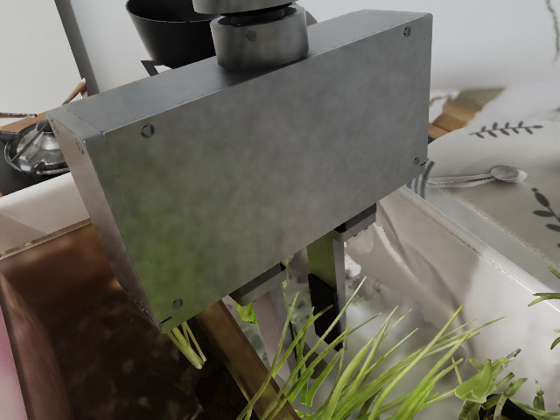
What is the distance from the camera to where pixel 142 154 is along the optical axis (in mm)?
146

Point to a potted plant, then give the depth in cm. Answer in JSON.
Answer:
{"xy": [481, 384], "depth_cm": 12.1}

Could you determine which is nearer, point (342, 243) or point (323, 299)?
point (342, 243)

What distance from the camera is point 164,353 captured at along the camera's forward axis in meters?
0.300

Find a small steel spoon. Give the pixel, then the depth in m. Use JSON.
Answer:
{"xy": [509, 174], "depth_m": 0.422}

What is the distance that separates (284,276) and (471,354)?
14.6cm

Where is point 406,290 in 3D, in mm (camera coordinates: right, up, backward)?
(87, -56, -319)

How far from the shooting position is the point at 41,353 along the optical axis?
0.266m

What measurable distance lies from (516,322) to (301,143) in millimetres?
164

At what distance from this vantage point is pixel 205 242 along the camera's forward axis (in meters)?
0.174

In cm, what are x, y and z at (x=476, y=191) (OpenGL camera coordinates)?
(17.6, 1.7, -41.4)

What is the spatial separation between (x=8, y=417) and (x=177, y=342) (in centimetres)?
9.7

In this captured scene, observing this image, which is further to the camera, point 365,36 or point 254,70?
point 365,36

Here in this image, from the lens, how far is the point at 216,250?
17.9 centimetres

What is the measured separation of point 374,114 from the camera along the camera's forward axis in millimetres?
210

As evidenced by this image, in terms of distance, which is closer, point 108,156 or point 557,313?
point 108,156

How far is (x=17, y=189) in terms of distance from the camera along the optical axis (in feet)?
1.791

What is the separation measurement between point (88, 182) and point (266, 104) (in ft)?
0.223

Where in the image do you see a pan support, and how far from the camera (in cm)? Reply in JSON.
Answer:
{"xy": [21, 155], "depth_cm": 51.4}

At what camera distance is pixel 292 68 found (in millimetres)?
171
